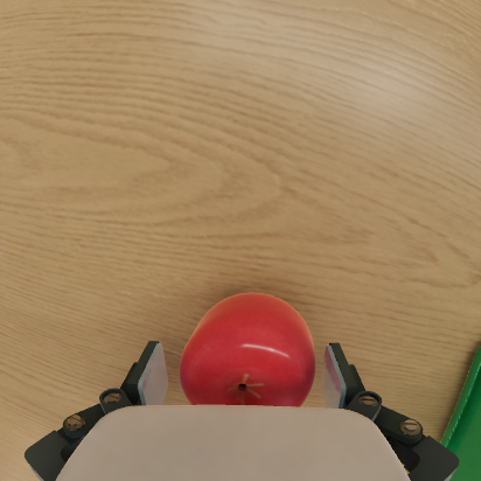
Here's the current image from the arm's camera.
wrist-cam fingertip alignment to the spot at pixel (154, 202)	0.053 meters left; 0.084 meters up
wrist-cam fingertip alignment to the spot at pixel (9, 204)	0.168 meters left; 0.091 meters up
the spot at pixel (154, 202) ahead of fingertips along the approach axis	0.030 meters
